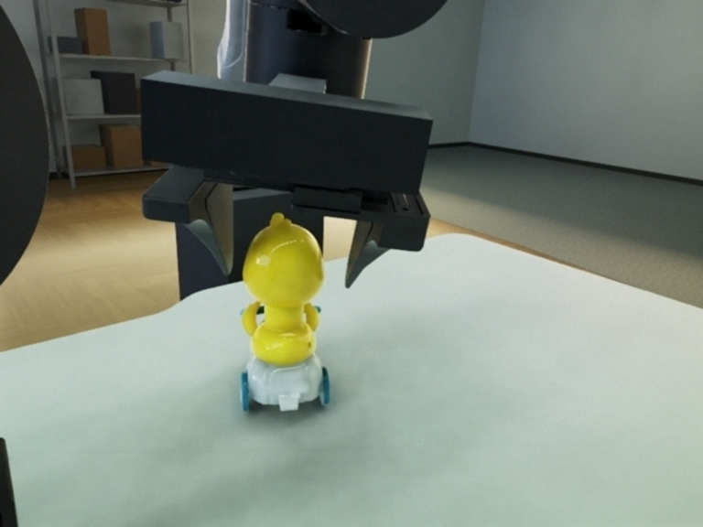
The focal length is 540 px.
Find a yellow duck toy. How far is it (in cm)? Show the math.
Pixel: (283, 273)
Edge pixels: (281, 214), (285, 410)
Apparent span = sqrt((285 - 281)^2 + (410 - 214)^2) = 196 px
Physical span: about 11.9 cm
Depth = focal length * physical span / apparent span = 540 * 11.9 / 196 = 32.8 cm
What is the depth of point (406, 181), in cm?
17.7
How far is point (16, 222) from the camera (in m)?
0.082
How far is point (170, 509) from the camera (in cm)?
26.8
